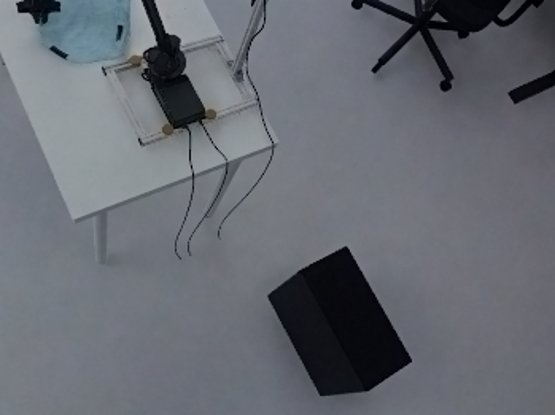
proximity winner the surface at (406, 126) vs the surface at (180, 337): The surface at (180, 337).
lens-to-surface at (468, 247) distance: 2.50 metres.
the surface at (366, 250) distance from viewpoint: 2.35 metres.
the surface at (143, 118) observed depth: 1.48 metres.
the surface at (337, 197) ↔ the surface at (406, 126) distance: 0.53 metres.
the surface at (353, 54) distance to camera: 2.68 metres.
